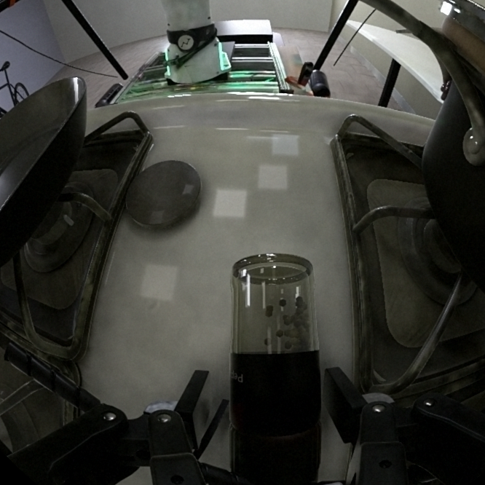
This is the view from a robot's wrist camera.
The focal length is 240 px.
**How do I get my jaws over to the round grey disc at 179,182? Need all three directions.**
6.3cm left, 11.9cm up, 5.6cm forward

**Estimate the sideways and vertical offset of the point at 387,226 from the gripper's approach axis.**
10.6cm right, 8.6cm up

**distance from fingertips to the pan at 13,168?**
29.0cm

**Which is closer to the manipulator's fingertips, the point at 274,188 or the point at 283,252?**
the point at 283,252

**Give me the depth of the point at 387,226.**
17.8cm

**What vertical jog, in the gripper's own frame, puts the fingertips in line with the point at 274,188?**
11.6cm up

